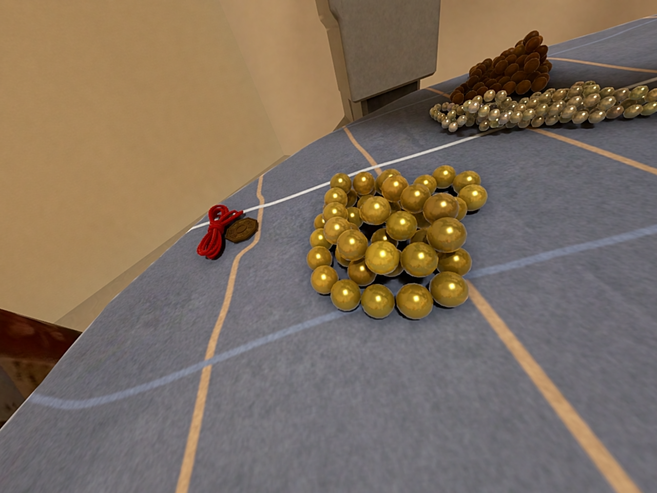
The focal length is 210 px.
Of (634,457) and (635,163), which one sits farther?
(635,163)

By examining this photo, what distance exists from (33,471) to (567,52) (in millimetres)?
409

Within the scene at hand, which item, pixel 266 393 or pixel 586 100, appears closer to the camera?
pixel 266 393

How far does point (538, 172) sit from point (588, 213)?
31 mm

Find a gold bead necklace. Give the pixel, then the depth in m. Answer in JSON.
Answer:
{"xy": [384, 245], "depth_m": 0.067}

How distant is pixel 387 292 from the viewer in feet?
0.227

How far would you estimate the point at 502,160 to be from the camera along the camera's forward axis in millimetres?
115

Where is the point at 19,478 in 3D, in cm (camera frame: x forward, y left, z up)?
(7.1, 10.3, -7.7)

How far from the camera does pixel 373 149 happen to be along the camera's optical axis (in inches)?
6.47

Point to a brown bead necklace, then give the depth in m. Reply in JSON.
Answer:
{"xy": [523, 60], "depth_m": 0.163}

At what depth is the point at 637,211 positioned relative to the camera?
7.6cm

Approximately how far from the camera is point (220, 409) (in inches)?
2.66

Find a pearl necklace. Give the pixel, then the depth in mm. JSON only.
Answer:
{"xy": [512, 114], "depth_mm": 124}

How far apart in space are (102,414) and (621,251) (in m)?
0.187

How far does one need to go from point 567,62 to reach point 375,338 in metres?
0.272

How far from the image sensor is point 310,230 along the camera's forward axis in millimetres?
119

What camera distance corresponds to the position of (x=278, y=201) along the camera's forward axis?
0.152 metres

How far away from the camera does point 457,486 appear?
0.045m

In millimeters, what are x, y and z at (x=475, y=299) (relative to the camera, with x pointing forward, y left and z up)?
(70, -48, -17)

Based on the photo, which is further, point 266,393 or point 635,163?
point 635,163

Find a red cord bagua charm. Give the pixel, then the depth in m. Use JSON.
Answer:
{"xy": [213, 229], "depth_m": 0.134}
